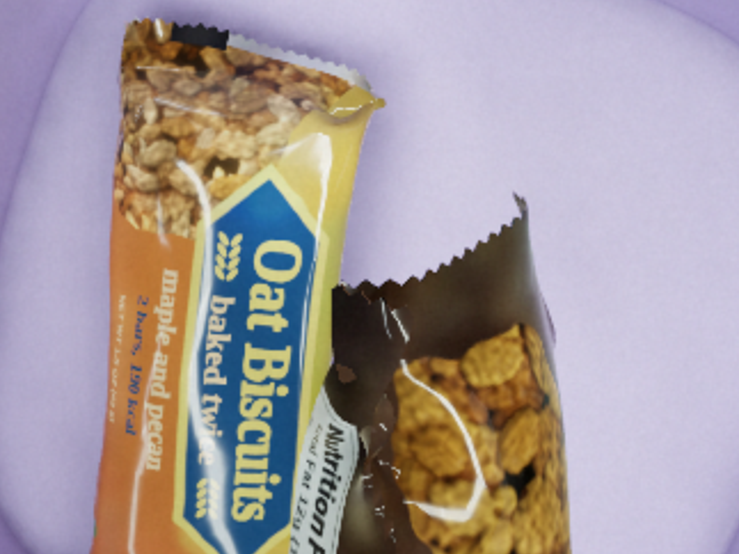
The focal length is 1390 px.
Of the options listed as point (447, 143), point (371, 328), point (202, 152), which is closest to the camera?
point (371, 328)

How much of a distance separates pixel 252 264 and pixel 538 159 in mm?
58

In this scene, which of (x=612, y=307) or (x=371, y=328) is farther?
(x=612, y=307)

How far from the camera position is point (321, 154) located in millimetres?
240

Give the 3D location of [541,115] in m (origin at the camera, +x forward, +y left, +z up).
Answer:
(0.258, -0.032, 0.030)

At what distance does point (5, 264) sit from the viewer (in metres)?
0.272

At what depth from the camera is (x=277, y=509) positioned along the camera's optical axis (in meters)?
0.257

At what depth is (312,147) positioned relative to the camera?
240 mm

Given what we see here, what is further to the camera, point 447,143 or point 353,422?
point 447,143

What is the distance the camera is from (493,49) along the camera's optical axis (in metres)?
0.255

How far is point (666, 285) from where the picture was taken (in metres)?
0.266

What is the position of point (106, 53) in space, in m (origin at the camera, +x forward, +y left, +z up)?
(0.259, 0.049, 0.041)

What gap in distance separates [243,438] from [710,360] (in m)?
0.092

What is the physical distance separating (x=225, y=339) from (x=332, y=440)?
110 millimetres

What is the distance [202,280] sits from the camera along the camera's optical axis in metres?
0.244

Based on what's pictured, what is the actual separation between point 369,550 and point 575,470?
0.145 m

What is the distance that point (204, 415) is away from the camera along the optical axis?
0.250 m
